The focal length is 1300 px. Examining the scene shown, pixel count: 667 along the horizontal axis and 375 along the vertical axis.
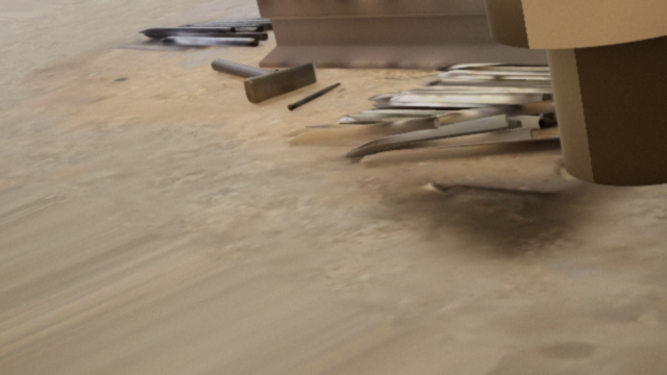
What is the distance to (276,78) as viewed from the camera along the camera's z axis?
4.844 feet

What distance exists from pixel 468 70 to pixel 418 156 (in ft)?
0.839

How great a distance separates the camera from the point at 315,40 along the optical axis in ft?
5.322

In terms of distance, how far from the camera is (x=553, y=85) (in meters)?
1.034

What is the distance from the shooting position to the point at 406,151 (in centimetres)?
116.2

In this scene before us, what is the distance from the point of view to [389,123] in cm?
121.6

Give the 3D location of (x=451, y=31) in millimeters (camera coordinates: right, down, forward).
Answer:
(133, -176, 1471)

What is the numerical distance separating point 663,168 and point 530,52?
1.407ft

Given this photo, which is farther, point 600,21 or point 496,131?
point 496,131

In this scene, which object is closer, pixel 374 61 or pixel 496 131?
pixel 496 131

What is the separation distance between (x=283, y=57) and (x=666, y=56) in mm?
747

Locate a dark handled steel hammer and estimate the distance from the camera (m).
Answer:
(262, 82), 1.468 m

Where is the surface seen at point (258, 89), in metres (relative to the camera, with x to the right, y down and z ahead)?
(-0.084, -0.111, 1.466)

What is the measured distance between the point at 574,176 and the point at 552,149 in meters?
0.076

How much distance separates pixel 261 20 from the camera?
6.241ft

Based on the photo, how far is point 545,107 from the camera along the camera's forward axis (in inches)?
46.45

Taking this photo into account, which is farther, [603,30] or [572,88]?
[572,88]

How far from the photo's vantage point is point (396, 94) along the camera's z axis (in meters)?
1.354
